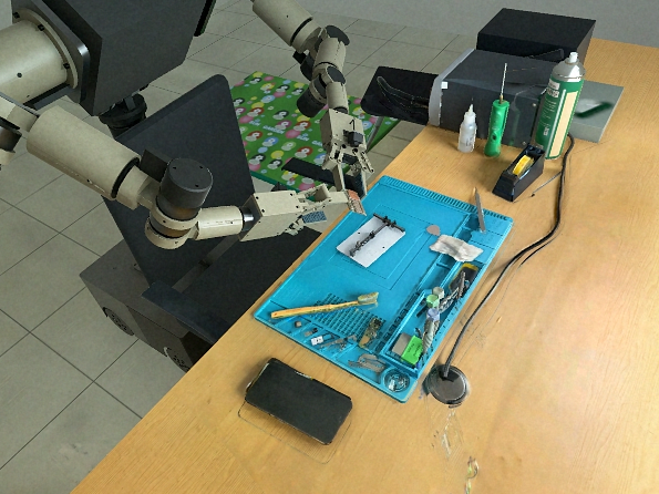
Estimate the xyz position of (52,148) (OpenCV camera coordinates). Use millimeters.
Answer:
(-334, -118, 587)

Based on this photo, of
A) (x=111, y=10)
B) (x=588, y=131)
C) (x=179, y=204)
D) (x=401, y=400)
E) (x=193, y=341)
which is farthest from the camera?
(x=193, y=341)

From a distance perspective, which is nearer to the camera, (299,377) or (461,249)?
(299,377)

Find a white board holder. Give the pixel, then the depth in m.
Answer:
(362, 242), 0.952 m

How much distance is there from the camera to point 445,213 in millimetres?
1014

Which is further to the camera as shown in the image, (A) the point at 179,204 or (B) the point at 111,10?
(B) the point at 111,10

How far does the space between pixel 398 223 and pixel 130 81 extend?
67.1 cm

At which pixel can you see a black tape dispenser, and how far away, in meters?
(508, 179), 1.003 meters

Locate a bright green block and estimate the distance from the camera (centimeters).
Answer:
[411,348], 78.7 centimeters

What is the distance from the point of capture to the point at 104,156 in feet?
1.952

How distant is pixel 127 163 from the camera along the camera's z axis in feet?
1.986

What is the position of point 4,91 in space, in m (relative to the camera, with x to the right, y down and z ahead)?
(-0.557, -0.267, 0.833)

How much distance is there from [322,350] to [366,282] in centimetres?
16.1

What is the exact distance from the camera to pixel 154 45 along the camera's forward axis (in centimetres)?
103.8

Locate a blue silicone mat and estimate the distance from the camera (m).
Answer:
[415,259], 0.932 m

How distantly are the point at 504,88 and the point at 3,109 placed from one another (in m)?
0.942

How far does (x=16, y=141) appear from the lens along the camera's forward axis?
2.014 ft

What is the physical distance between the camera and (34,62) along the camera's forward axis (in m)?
0.857

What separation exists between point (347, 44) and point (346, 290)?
2.360 ft

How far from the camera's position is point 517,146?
44.74 inches

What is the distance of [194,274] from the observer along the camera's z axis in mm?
1604
